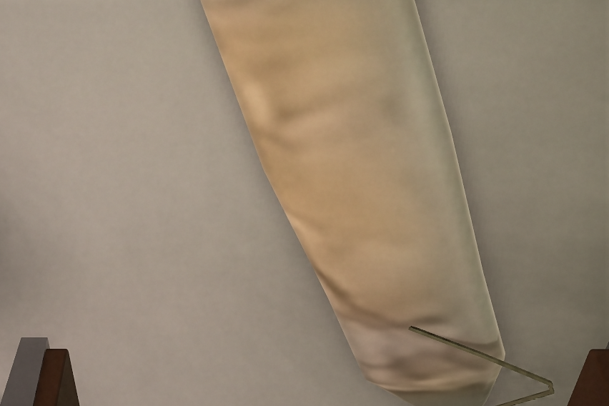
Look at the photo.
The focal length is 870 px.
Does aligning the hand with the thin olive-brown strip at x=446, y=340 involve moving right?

Yes.

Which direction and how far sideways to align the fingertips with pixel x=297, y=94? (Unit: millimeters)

3 mm to the left.

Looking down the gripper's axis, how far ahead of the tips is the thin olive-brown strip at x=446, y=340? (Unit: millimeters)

34 mm.

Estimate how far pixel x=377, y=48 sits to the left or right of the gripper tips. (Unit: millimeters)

9 mm to the right.

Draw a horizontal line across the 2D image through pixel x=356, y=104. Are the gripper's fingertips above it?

No.

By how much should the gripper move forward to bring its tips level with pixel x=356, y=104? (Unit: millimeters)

36 mm.

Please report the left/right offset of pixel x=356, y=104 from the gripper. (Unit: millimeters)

6 mm to the right.

